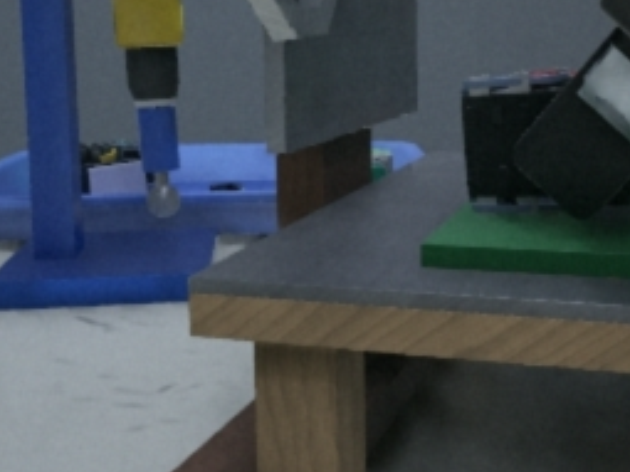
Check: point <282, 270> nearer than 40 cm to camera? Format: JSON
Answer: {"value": true}
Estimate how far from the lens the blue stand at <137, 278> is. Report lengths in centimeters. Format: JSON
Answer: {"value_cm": 41.3}
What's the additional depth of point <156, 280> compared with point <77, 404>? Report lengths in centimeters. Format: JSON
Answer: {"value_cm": 10.3}
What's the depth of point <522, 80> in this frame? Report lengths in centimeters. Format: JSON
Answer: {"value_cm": 21.0}
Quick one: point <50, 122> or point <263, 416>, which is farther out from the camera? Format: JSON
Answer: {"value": "point <50, 122>"}
